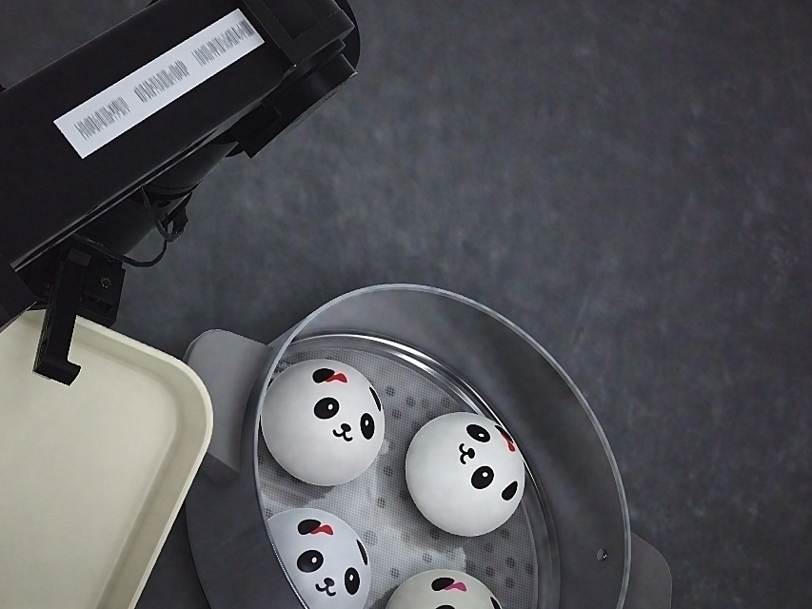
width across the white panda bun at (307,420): 0.07 m
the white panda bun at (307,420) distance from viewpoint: 1.41 m
